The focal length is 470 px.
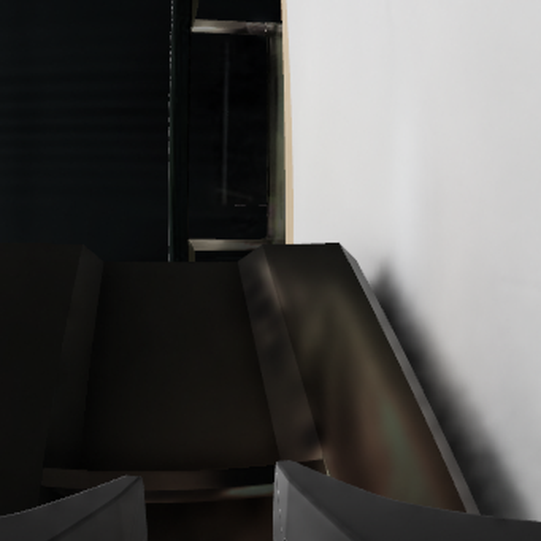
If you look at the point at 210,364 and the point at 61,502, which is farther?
the point at 210,364

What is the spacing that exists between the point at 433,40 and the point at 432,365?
108mm

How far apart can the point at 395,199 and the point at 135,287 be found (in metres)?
0.10

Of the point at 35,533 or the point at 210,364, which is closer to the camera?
the point at 35,533

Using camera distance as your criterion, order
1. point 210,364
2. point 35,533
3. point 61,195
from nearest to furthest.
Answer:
1. point 35,533
2. point 210,364
3. point 61,195

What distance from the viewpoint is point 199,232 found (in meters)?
2.01

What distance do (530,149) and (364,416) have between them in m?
0.08

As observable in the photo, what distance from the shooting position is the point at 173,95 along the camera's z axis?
0.94 meters

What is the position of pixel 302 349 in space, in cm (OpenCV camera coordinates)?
(0.9, 2.3, 13.9)

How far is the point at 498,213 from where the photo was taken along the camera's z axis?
118mm

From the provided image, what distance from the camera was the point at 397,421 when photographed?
0.12 meters

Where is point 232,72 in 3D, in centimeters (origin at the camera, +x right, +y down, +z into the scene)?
(-15.5, -83.1, 186.4)

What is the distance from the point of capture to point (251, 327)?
15.5 centimetres

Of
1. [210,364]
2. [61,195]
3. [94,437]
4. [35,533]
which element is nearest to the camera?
[35,533]

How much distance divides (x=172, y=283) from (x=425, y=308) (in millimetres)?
89

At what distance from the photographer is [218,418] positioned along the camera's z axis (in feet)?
0.41

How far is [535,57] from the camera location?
0.10m

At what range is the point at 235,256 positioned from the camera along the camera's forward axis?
6.762 feet

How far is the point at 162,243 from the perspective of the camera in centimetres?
198.2

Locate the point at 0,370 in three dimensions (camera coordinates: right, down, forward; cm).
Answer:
(-7.2, 3.0, 11.4)

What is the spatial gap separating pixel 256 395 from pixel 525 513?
0.08 m

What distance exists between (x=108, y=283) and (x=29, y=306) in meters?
0.03

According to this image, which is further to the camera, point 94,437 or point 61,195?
point 61,195
